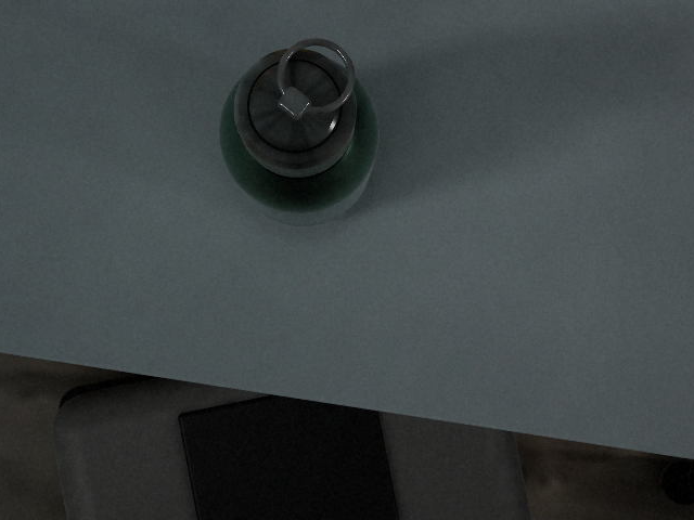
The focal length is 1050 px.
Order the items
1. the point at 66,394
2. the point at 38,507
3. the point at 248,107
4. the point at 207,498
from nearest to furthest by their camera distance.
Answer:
1. the point at 248,107
2. the point at 207,498
3. the point at 66,394
4. the point at 38,507

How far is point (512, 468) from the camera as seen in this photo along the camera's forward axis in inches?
42.45

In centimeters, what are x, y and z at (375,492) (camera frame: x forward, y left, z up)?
(105.7, -2.9, -23.4)

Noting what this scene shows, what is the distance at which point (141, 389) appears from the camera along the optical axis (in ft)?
3.546

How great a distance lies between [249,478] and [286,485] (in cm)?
3.8

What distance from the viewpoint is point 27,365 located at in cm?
126.2

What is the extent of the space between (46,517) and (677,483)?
29.32 inches

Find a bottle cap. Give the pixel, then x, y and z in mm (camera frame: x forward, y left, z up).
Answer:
[287,135], at (371, 21, 44)

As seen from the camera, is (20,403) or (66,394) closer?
(66,394)

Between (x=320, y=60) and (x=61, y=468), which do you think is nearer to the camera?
(x=320, y=60)

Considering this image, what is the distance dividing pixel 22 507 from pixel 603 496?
69.8 cm

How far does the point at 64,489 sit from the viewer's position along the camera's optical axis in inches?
42.23

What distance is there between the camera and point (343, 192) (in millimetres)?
421

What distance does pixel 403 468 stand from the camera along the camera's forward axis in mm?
1065

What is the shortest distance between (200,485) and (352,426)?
6.47 inches

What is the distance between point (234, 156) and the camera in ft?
1.360

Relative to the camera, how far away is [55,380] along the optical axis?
1.262 metres

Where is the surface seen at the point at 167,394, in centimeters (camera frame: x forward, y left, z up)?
(107.1, 18.3, -13.8)
